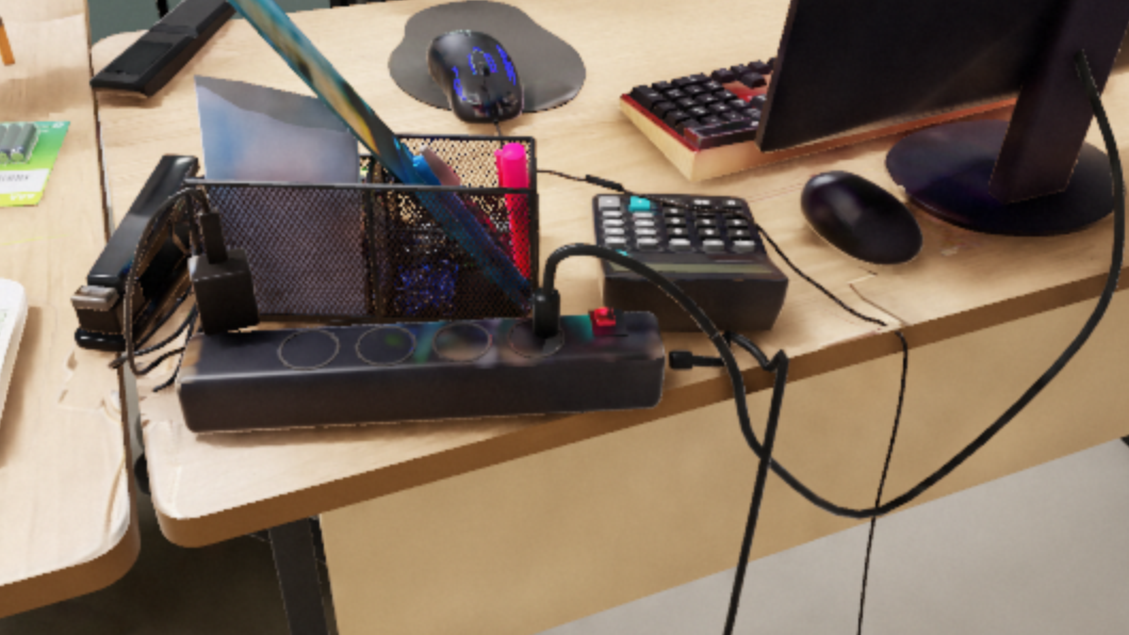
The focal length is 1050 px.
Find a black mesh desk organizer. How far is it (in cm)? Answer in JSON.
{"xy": [482, 301], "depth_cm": 69.8}
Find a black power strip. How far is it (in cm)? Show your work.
Position in the image: (331, 382)
Edges: (174, 384), (664, 356)
Span in the image = √((664 - 174)² + (384 - 356)²) = 491 px
Real span ≈ 27.1 cm
Depth = focal length × real span / span in the image = 1050 × 27.1 / 491 = 58.0 cm
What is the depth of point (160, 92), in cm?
90.6
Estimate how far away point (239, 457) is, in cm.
58.5
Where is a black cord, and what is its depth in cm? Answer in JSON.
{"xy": [139, 252], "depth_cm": 56.0}
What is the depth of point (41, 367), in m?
0.63
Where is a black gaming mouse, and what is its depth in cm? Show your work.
Position in the image: (486, 84)
Edges: (445, 92), (510, 59)
Span in the image = √((510 - 445)² + (92 - 59)²) = 73 px
Real span ≈ 6.5 cm
Depth = focal length × real span / span in the image = 1050 × 6.5 / 73 = 93.5 cm
